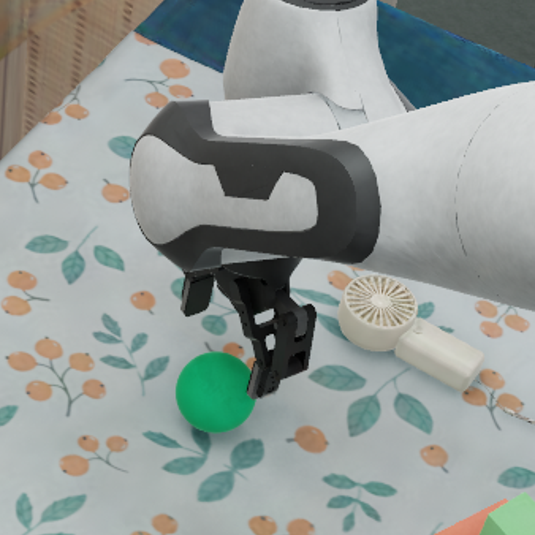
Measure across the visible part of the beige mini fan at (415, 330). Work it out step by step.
Actual span ≈ 12.7 cm
Endpoints: (341, 297), (484, 361)
Apparent span = √((484 − 341)² + (361 − 297)²) = 157 px
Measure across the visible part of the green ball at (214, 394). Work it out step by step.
Actual span ≈ 6.1 cm
Endpoints: (208, 353), (221, 432)
Apparent span = √((221 − 208)² + (432 − 353)²) = 80 px
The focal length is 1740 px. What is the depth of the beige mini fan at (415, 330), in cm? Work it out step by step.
Distance = focal length × actual span ÷ apparent span = 1740 × 12.7 ÷ 157 = 140.8 cm
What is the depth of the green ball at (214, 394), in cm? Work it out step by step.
Distance = focal length × actual span ÷ apparent span = 1740 × 6.1 ÷ 80 = 132.7 cm
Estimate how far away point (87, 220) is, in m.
1.48
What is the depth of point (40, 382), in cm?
135.8
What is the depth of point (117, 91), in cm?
159.7
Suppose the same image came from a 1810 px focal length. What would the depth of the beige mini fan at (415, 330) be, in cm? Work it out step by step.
Distance = focal length × actual span ÷ apparent span = 1810 × 12.7 ÷ 157 = 146.4 cm
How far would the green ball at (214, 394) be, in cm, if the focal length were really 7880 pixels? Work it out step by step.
Distance = focal length × actual span ÷ apparent span = 7880 × 6.1 ÷ 80 = 600.9 cm
